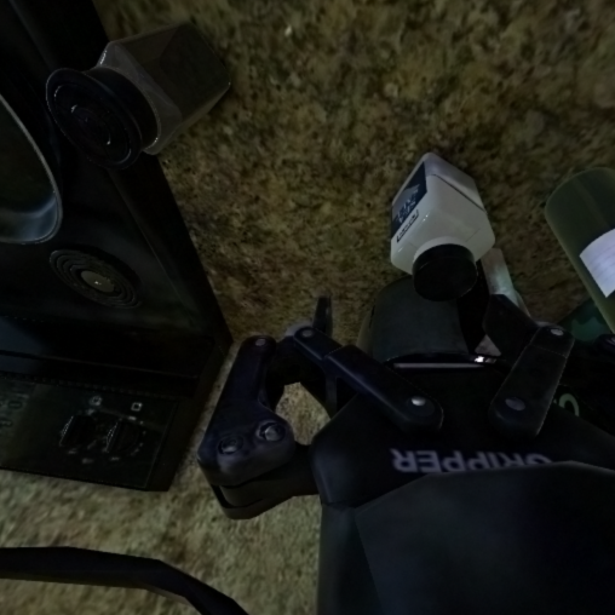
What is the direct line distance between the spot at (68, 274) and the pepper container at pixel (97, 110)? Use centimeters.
42.4

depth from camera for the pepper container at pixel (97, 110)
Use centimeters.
20.9

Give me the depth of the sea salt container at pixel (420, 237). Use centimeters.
25.8

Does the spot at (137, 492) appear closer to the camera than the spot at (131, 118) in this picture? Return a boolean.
false

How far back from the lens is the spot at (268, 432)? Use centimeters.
7.2

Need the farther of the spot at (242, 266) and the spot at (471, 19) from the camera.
spot at (242, 266)

